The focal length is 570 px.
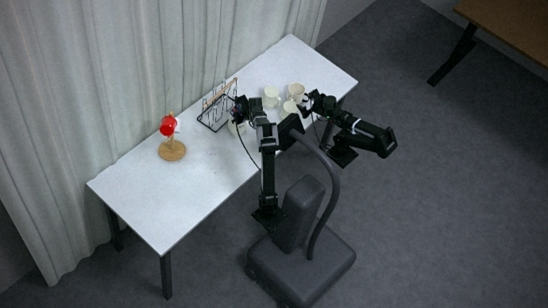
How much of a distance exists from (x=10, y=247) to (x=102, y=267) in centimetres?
53.8

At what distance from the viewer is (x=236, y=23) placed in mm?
2827

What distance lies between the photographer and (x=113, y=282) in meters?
3.167

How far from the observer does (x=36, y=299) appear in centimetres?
305.6

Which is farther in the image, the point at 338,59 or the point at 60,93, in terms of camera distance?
the point at 338,59

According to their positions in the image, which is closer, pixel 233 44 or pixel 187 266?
pixel 233 44

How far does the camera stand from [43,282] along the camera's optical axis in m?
3.111

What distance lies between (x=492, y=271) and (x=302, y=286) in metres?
1.282

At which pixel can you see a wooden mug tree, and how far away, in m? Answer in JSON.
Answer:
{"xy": [171, 148], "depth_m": 2.792}

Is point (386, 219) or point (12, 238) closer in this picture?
point (12, 238)

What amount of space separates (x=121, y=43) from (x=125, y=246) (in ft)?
4.845

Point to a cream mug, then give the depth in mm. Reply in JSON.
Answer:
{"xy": [273, 95], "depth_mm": 2984}

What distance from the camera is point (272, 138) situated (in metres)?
2.357

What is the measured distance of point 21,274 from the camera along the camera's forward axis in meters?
3.085

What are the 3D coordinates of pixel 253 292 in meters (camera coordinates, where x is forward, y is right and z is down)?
(3.244, -0.116, 0.792)

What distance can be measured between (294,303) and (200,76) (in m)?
1.293

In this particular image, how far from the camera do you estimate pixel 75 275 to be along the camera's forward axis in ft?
10.357

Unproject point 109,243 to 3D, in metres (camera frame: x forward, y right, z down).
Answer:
(3.290, -0.961, 0.521)

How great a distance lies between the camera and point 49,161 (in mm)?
2348
